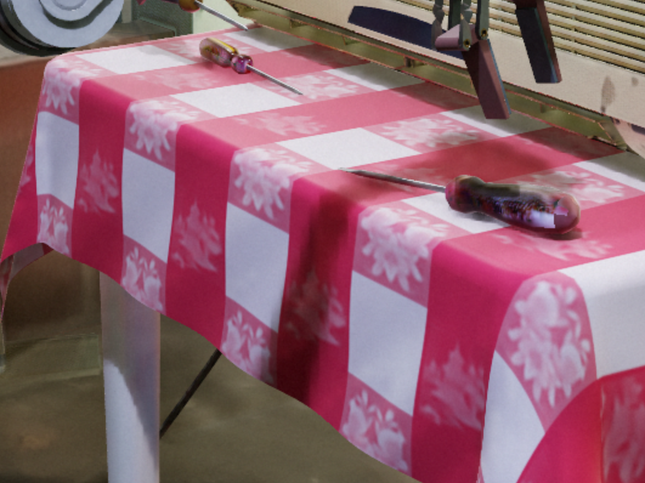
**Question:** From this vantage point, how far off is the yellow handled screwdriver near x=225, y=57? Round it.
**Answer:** 1.9 meters

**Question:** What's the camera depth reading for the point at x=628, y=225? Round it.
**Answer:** 1.4 meters

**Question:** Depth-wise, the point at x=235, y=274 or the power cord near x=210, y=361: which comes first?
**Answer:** the point at x=235, y=274

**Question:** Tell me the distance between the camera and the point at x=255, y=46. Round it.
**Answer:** 2.0 meters

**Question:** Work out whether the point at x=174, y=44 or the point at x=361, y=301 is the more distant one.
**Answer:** the point at x=174, y=44

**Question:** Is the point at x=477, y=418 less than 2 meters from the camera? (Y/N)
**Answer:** Y

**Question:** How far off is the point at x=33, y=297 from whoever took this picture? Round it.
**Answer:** 3.2 meters

